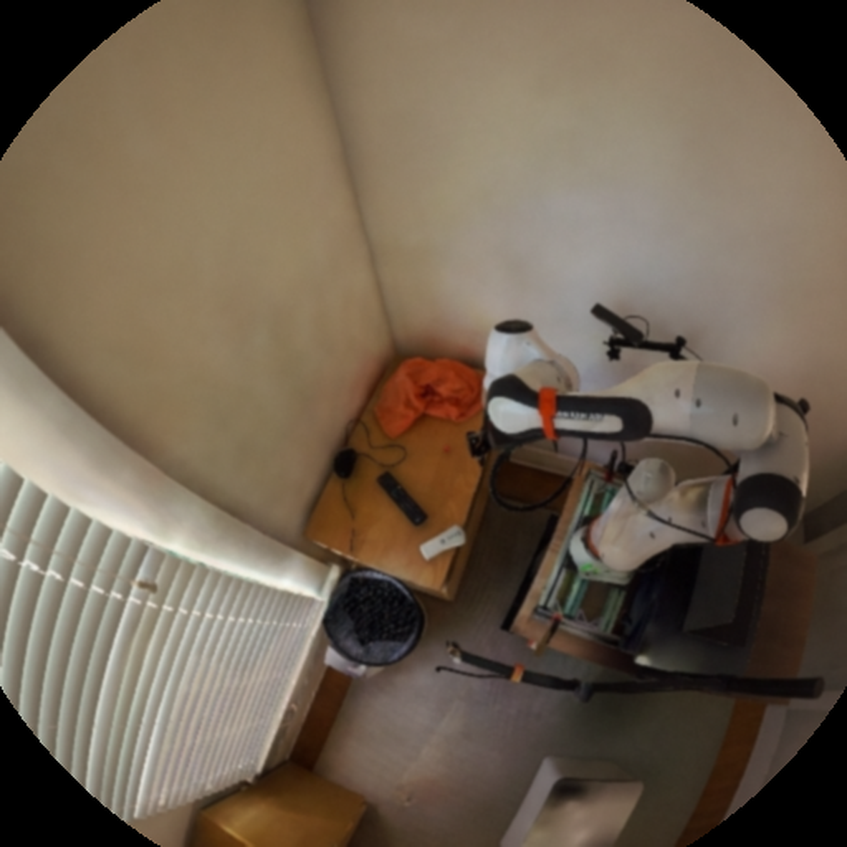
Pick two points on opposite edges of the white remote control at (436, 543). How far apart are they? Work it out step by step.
Real size ≈ 13.5 cm
Edge pixels: (421, 551), (464, 532)
Apparent size = √((464 - 421)² + (551 - 532)²) = 47 px
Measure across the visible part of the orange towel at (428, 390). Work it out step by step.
Real size ≈ 22.3 cm
Edge pixels: (420, 357), (434, 415)
Apparent size = √((434 - 420)² + (415 - 357)²) = 60 px
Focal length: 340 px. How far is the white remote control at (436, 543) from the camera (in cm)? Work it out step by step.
Distance = focal length · real size / apparent size = 340 · 13.5 / 47 = 97.7 cm
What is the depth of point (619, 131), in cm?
48.2
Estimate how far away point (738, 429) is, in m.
0.272
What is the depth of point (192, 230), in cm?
46.3
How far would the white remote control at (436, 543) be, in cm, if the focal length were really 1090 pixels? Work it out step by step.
Distance = focal length · real size / apparent size = 1090 · 13.5 / 47 = 313.1 cm
